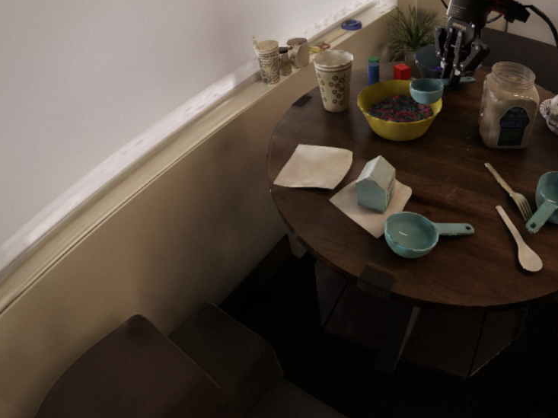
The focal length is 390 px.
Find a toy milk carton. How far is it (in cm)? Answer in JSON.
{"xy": [371, 186], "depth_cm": 60.2}
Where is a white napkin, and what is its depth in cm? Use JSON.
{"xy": [326, 166], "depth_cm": 73.9}
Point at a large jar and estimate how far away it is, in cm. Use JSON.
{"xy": [497, 122], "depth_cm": 67.8}
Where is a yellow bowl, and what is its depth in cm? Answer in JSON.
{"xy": [384, 132], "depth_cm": 75.7}
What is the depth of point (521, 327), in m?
0.88
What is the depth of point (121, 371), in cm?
80.5
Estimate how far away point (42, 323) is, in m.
0.87
